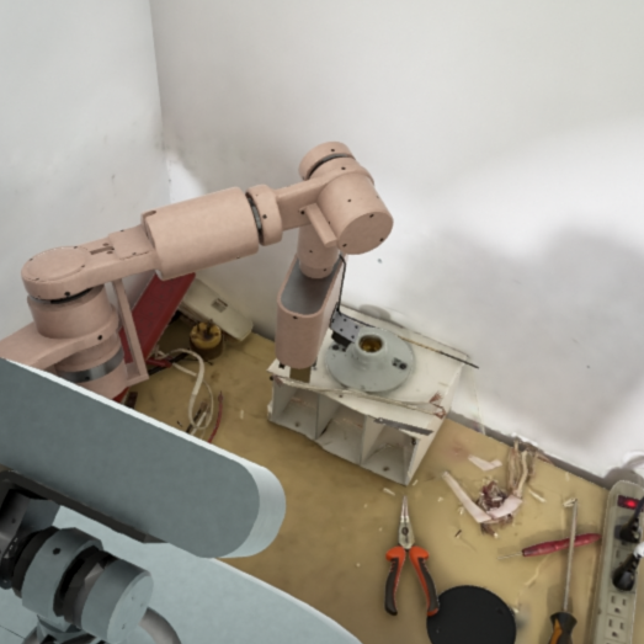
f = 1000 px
The white box seen at (387, 451) appears at a camera distance of 53.0 in.
The yellow round plug seen at (207, 349) lies at roughly 56.4 in from the camera.
The black round disc seen at (490, 633) appears at a camera distance of 45.9 in.
Depth-wise, of pixel (436, 639) and pixel (90, 374), the nearer is pixel (90, 374).
